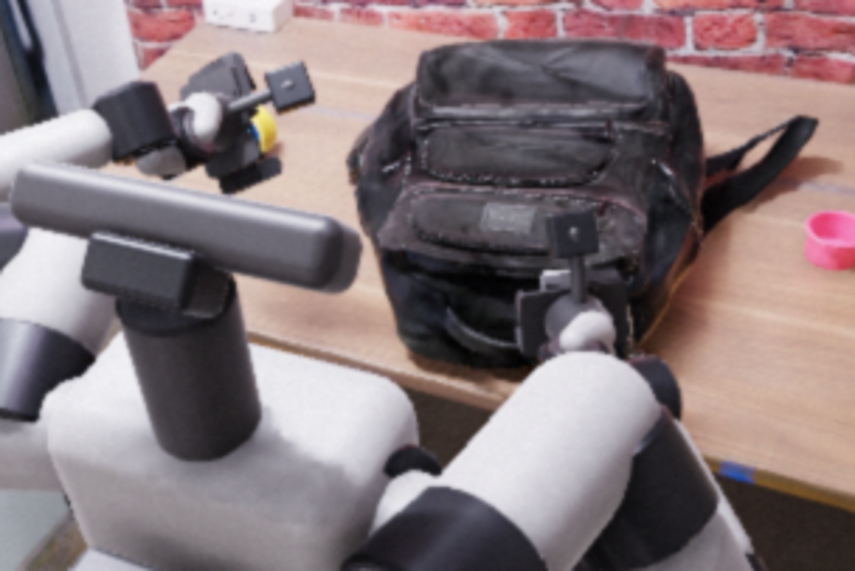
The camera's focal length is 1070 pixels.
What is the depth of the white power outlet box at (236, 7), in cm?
183.4
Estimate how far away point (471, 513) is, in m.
0.519
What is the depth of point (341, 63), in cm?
172.5
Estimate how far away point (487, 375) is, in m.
1.160
